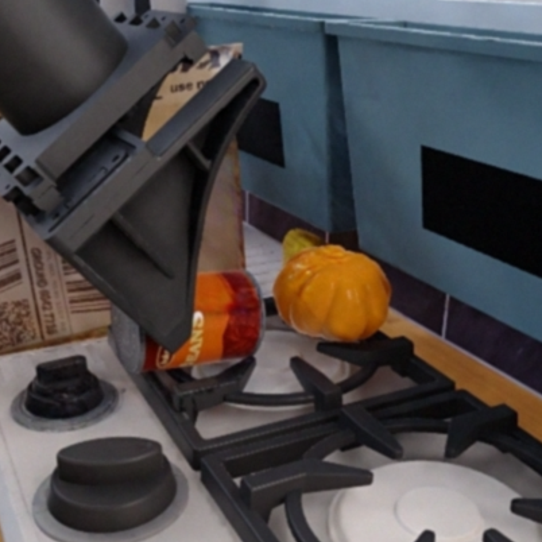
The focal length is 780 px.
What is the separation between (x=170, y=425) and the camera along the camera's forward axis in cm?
35.0

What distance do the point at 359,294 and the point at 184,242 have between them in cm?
10.8

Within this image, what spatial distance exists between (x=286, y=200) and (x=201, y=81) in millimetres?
130

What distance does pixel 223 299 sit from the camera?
368 millimetres

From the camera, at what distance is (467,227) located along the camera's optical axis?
0.387m

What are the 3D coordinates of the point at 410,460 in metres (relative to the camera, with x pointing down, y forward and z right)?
(0.082, 0.334, 0.060)

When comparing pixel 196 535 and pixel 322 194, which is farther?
pixel 322 194

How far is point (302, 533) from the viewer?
26.7cm

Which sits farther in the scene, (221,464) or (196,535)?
(221,464)

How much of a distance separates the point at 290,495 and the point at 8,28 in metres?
0.192

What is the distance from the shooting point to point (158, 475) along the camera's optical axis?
0.992 ft

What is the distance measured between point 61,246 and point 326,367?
172mm

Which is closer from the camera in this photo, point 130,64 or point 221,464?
point 130,64

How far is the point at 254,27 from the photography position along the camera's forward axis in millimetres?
527

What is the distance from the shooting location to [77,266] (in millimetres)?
282

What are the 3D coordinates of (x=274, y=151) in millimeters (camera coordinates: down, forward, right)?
(-84, 552, 2)

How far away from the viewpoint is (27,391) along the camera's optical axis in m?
0.367
